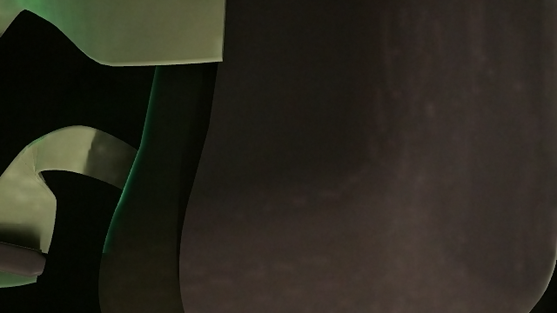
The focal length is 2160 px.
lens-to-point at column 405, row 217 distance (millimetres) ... 527
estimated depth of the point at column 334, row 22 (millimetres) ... 548
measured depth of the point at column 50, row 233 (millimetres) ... 631
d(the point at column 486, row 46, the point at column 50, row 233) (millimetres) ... 150
